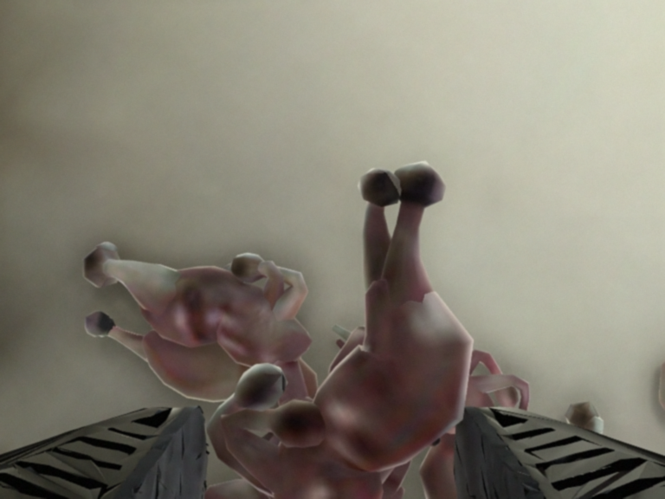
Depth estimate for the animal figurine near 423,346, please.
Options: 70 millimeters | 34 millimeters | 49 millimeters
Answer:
70 millimeters
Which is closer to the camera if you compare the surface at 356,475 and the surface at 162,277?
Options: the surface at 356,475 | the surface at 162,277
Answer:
the surface at 356,475
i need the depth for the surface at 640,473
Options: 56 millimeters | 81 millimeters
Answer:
56 millimeters
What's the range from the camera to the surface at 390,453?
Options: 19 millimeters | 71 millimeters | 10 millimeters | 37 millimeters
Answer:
71 millimeters
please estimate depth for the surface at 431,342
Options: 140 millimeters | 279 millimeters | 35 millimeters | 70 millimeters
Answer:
70 millimeters
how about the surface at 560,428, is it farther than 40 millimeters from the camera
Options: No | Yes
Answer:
Yes
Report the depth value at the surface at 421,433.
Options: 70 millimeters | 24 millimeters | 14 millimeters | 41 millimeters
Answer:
70 millimeters
